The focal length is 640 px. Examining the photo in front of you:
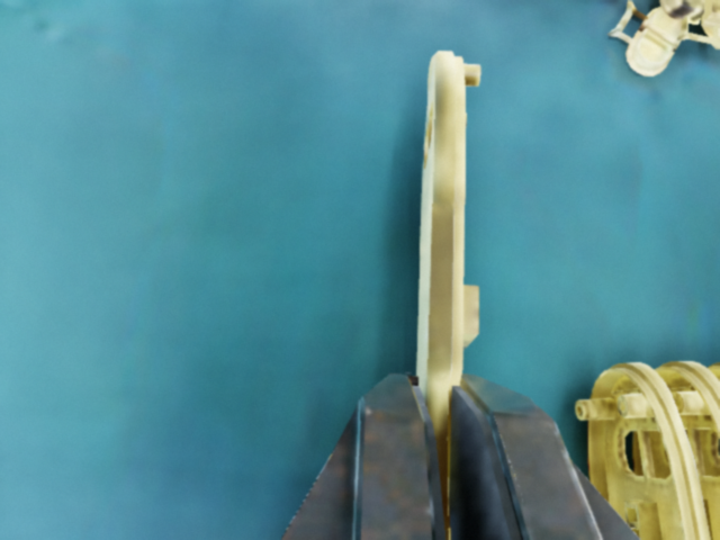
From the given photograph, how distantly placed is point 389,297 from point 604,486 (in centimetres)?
5.7

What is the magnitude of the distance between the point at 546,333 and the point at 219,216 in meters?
0.073

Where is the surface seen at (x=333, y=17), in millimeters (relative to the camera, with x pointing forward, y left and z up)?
(151, 6, 59)

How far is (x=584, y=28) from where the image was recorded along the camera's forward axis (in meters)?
0.157

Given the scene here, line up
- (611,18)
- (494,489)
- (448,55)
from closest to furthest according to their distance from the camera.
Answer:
(494,489) < (448,55) < (611,18)

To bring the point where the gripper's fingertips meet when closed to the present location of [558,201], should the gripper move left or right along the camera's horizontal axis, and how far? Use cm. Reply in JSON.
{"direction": "right", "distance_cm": 3.2}

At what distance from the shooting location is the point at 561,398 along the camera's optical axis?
134 millimetres

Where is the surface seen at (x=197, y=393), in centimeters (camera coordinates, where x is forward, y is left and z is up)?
(12.7, 3.2, -2.4)

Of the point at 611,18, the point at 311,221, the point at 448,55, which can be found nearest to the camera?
the point at 448,55

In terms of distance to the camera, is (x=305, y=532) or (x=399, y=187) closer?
(x=305, y=532)

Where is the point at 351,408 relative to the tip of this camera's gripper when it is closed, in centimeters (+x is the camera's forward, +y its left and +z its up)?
(2.4, 1.4, -0.9)

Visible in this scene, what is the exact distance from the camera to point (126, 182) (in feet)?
0.446

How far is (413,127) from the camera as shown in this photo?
0.478 ft

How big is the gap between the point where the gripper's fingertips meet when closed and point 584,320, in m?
0.050

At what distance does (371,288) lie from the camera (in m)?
0.135

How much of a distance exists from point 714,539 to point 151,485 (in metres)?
0.101

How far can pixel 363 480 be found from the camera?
0.208ft

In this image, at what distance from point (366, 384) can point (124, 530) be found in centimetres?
5.3

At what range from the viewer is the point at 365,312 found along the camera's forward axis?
13.4 centimetres

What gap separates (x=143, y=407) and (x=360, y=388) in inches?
1.68

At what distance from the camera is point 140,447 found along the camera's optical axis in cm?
12.3

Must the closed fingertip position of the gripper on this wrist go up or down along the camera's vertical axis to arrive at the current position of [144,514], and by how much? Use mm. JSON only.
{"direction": "down", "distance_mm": 27}

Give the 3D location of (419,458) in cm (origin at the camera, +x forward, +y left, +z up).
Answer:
(6.7, -0.6, -2.0)

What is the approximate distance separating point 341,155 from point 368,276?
2.8cm

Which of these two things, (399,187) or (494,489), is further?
(399,187)

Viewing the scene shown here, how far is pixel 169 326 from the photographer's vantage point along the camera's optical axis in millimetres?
129
